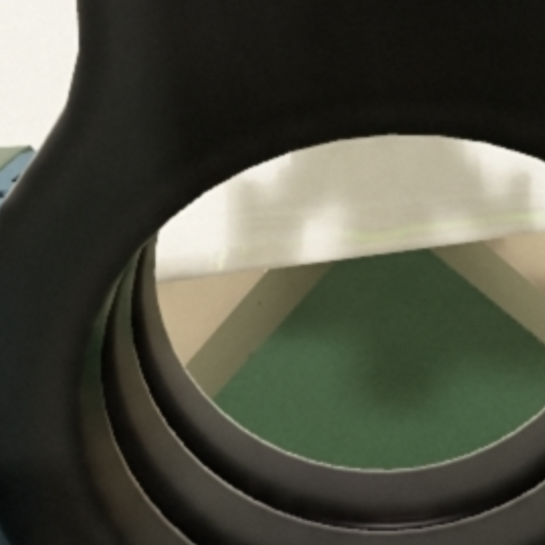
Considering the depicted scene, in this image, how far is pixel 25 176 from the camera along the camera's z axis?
0.05 metres

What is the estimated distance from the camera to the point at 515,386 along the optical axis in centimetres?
74.4

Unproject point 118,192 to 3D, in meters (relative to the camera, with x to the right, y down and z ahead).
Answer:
(-0.008, -0.004, 0.049)

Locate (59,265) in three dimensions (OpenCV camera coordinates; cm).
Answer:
(-1.2, 0.0, 5.1)

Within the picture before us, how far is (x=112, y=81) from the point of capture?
46 mm

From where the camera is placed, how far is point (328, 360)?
2.447ft

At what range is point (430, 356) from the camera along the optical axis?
2.419ft

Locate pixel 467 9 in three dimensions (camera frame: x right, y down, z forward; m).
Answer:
(0.010, -0.013, 0.043)

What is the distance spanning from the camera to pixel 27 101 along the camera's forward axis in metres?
0.22

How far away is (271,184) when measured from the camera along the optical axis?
221mm

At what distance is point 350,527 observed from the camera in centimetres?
8.2

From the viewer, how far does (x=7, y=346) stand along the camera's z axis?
2.10 inches
